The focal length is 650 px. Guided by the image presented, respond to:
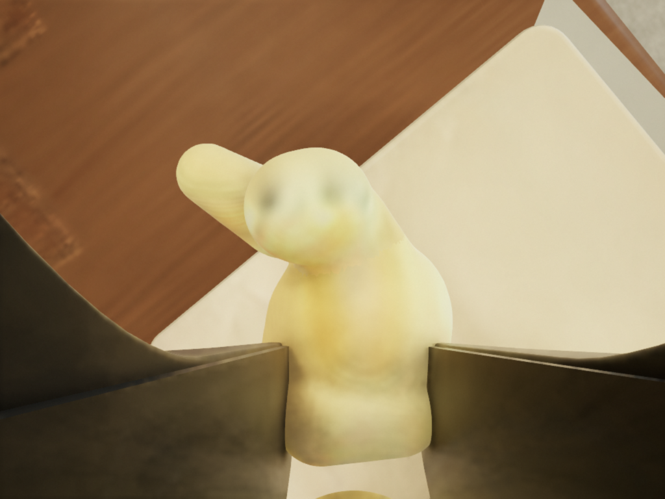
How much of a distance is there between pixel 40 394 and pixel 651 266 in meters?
0.19

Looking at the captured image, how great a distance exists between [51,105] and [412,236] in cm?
18.6

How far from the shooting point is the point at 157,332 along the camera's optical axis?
11.15 inches

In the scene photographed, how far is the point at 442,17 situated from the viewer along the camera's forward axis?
0.932ft

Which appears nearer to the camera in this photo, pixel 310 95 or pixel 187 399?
pixel 187 399

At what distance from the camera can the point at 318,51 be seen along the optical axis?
0.932ft

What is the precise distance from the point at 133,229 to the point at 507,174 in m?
0.17

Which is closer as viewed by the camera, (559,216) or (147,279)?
(559,216)

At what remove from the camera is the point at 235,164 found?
10.1cm

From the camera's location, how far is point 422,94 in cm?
28.4

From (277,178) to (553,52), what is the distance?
0.425 feet

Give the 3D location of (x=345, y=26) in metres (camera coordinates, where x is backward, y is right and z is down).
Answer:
(-0.284, 0.006, -0.097)

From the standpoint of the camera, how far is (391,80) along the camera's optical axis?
0.932 ft

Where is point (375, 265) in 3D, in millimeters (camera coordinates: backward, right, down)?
(-92, 6, 2)

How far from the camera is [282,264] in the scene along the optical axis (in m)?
0.18

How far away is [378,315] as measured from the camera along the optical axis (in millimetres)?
90

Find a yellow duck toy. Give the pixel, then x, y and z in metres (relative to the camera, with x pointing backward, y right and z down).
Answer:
[328,296], at (-0.092, -0.001, 0.007)

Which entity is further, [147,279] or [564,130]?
[147,279]
